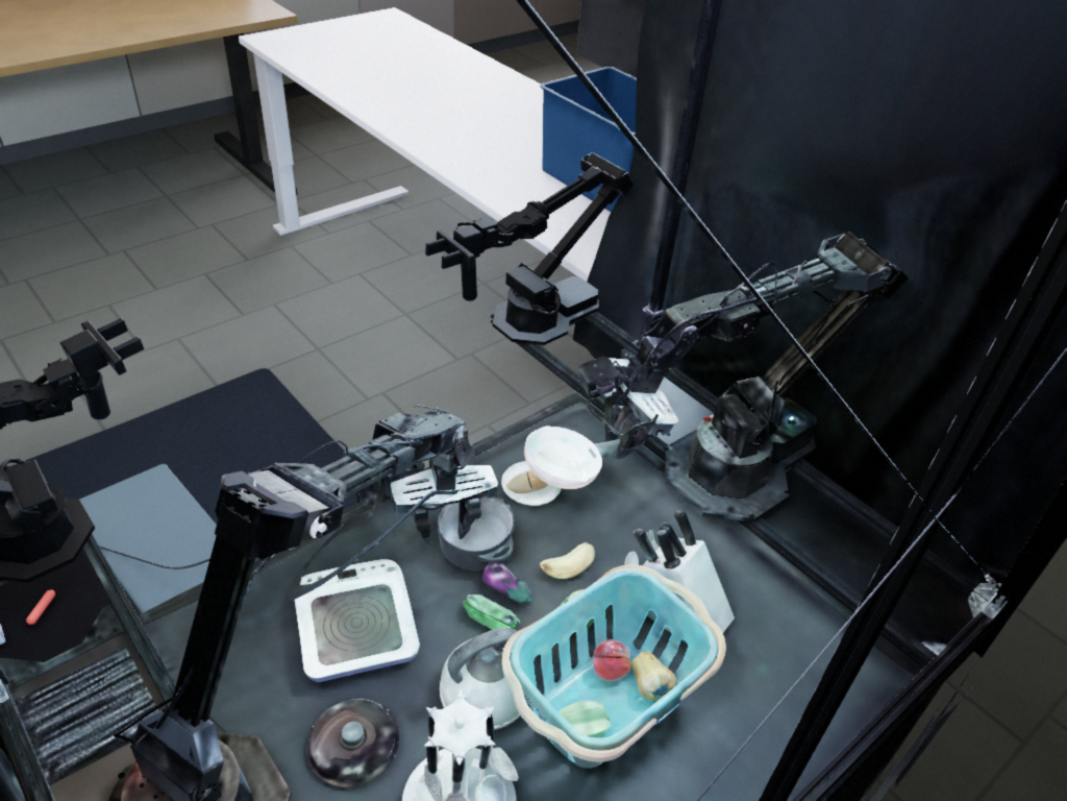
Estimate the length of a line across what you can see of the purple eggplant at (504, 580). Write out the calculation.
True size: about 8.3 cm
Edge pixels: (485, 567), (532, 599)
Apparent size = sqrt((532 - 485)^2 + (599 - 567)^2) = 57 px
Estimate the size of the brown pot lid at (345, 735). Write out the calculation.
True size: about 11.1 cm
Edge pixels: (323, 713), (382, 772)
Apparent size = sqrt((382 - 323)^2 + (772 - 713)^2) = 83 px
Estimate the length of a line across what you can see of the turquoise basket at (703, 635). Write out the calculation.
True size: about 18.5 cm
Edge pixels: (564, 603), (662, 719)
Apparent size = sqrt((662 - 564)^2 + (719 - 603)^2) = 152 px
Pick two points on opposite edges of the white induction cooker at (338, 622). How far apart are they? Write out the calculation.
True size: about 15.3 cm
Edge pixels: (299, 632), (410, 606)
Apparent size = sqrt((410 - 299)^2 + (632 - 606)^2) = 114 px
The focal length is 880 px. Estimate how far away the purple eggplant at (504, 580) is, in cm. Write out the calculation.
Distance = focal length * true size / apparent size = 880 * 8.3 / 57 = 128.1 cm
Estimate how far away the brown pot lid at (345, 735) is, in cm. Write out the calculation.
Distance = focal length * true size / apparent size = 880 * 11.1 / 83 = 117.7 cm
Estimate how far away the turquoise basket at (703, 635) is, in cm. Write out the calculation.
Distance = focal length * true size / apparent size = 880 * 18.5 / 152 = 107.1 cm
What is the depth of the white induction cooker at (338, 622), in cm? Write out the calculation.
Distance = focal length * true size / apparent size = 880 * 15.3 / 114 = 118.1 cm
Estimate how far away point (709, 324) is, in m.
1.195
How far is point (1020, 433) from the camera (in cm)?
119.3
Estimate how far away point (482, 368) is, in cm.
288.9
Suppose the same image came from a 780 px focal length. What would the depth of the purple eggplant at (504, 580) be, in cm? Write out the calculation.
Distance = focal length * true size / apparent size = 780 * 8.3 / 57 = 113.6 cm
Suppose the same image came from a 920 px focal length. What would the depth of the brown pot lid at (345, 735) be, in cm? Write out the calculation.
Distance = focal length * true size / apparent size = 920 * 11.1 / 83 = 123.0 cm
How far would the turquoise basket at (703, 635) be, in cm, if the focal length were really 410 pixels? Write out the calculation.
Distance = focal length * true size / apparent size = 410 * 18.5 / 152 = 49.9 cm
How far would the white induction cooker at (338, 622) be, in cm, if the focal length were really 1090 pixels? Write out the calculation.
Distance = focal length * true size / apparent size = 1090 * 15.3 / 114 = 146.3 cm
